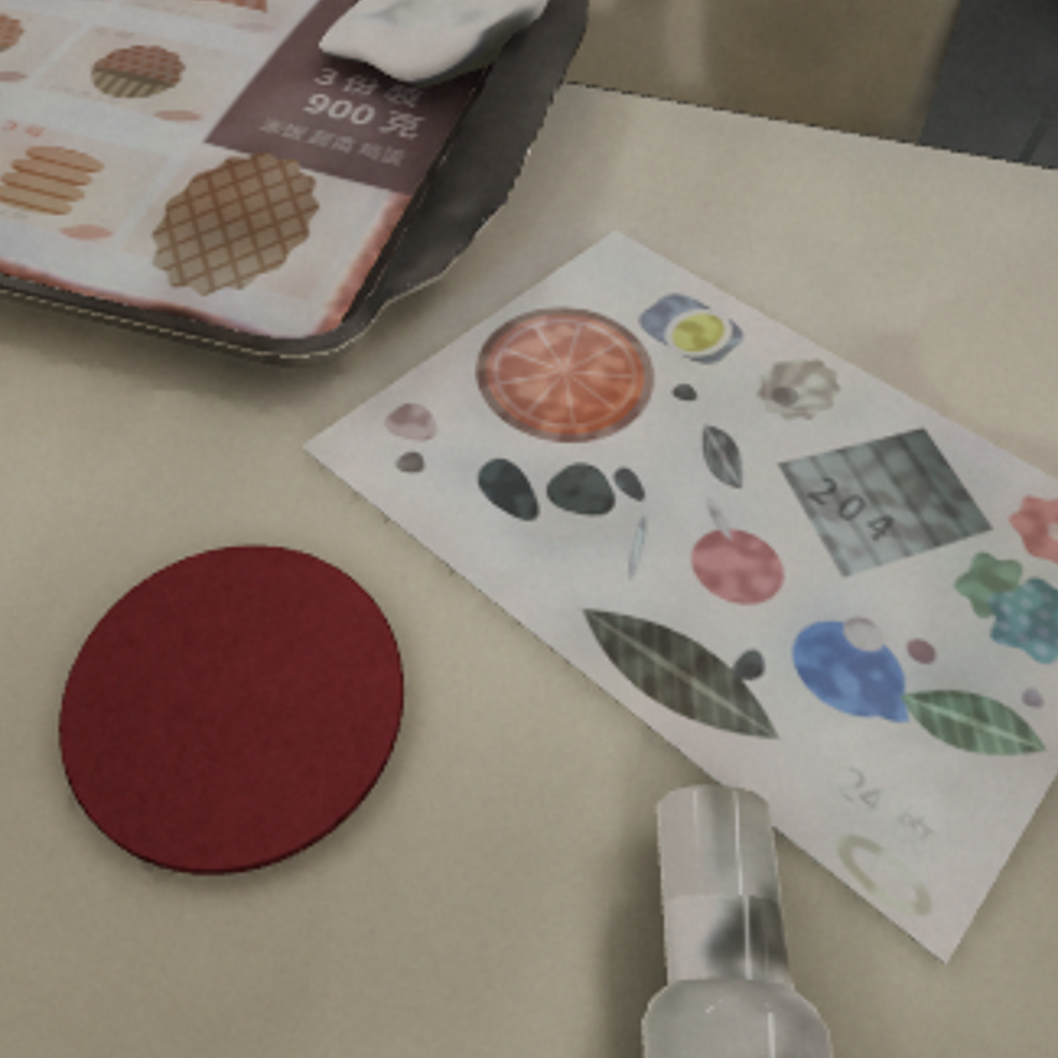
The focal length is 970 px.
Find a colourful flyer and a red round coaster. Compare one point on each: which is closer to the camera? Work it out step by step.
Colourful flyer: at (668, 496), depth ≈ 29.1 cm
Red round coaster: at (236, 730), depth ≈ 25.3 cm
Comparison: 25.3 < 29.1
Answer: red round coaster
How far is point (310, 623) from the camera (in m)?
0.270
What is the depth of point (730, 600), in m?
0.271
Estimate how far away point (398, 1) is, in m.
0.404
